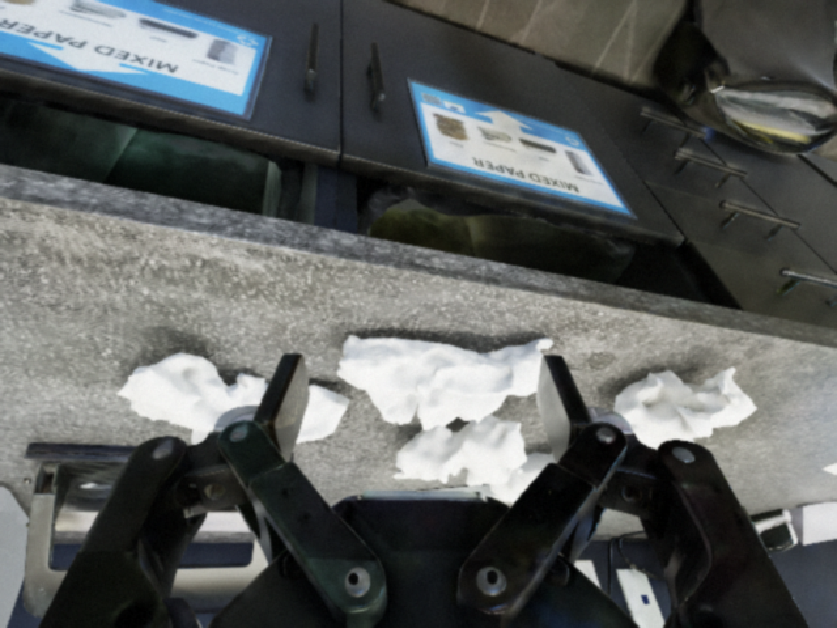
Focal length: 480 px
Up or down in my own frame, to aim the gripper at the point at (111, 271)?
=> Down.
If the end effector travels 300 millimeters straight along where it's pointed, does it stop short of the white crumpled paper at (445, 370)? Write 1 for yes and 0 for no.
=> 0
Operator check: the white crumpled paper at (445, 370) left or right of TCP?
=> Right.
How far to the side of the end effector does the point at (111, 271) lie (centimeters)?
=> Left: 22.0 centimeters.
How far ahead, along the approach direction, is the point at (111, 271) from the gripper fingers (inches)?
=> About 6.2 inches.
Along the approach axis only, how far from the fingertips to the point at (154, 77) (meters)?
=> About 0.354 meters.
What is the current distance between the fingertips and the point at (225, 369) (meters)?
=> About 0.309 meters.
